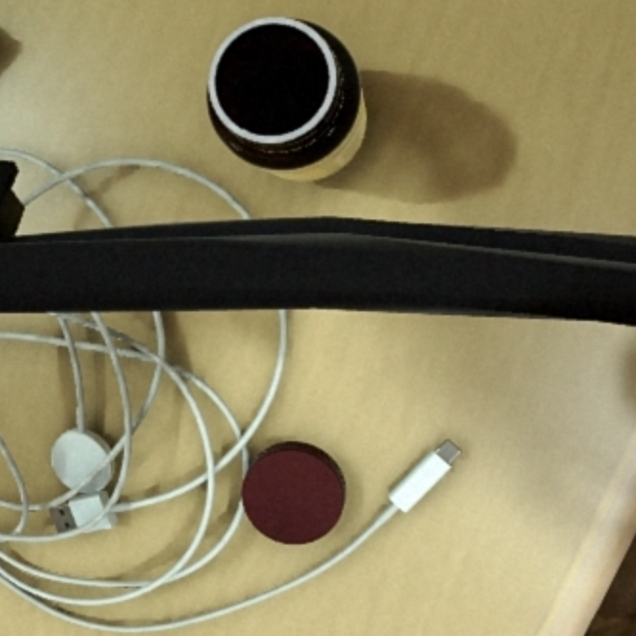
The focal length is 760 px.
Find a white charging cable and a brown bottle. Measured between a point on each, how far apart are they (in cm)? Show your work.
White charging cable: at (136, 423), depth ≈ 27.9 cm
Brown bottle: at (268, 71), depth ≈ 27.1 cm
Offset across the image ≈ 14.1 cm
Depth offset = 27.9 - 27.1 = 0.8 cm
Straight-line distance = √(offset across the image² + depth offset²) = √(14.1² + 0.8²) = 14.1 cm
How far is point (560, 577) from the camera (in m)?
0.298
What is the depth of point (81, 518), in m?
0.290
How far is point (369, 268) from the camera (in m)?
0.045
